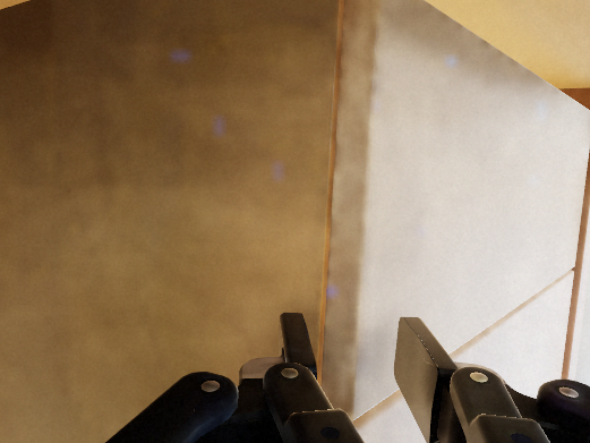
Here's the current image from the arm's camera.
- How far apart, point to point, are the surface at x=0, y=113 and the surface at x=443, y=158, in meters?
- 0.250 metres.
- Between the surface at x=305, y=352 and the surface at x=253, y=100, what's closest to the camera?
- The surface at x=305, y=352.
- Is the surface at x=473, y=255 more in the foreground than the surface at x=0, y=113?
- Yes.
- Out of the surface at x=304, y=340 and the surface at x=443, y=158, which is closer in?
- The surface at x=304, y=340.
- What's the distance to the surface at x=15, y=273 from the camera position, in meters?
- 0.300 metres.
